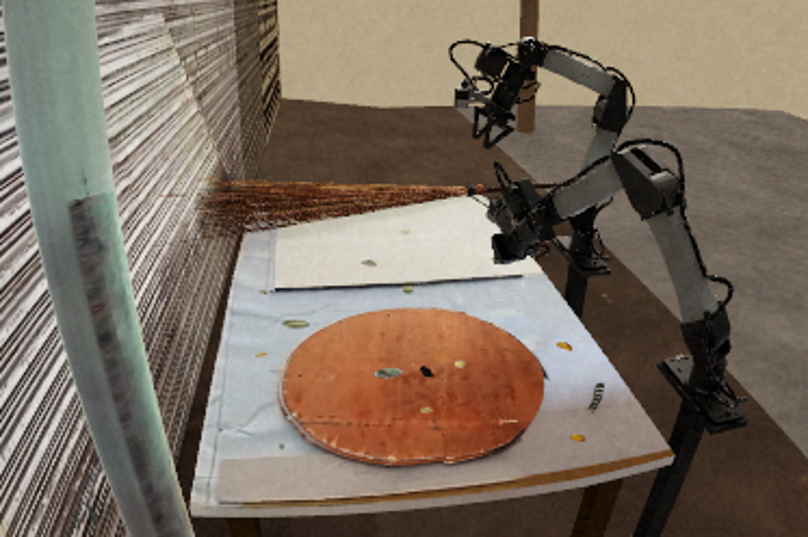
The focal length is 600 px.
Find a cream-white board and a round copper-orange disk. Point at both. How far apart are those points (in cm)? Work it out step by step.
Cream-white board: pixel (442, 228), depth ≈ 170.0 cm
Round copper-orange disk: pixel (360, 429), depth ≈ 92.4 cm
Gap in the image plane ≈ 37.5 cm
Depth gap = 170.0 − 92.4 = 77.6 cm
Straight-line distance = √(gap in the image plane² + depth gap²) = √(37.5² + 77.6²) = 86.2 cm
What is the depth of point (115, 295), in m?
0.562
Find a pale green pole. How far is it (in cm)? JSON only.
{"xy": [72, 258], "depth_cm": 52.5}
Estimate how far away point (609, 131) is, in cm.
134.7
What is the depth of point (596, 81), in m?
1.321
